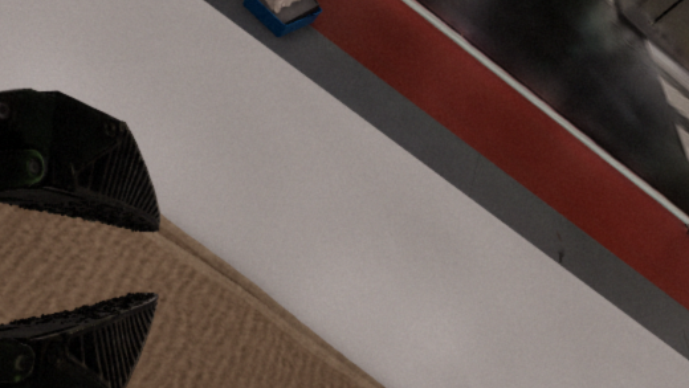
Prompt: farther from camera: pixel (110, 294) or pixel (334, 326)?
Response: Pixel (334, 326)

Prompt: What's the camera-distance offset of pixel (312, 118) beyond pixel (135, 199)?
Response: 33.8 centimetres

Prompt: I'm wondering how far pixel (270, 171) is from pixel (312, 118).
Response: 9.3 centimetres

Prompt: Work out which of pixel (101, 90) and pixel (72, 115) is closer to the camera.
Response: Pixel (72, 115)

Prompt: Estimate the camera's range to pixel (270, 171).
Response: 43.7 centimetres

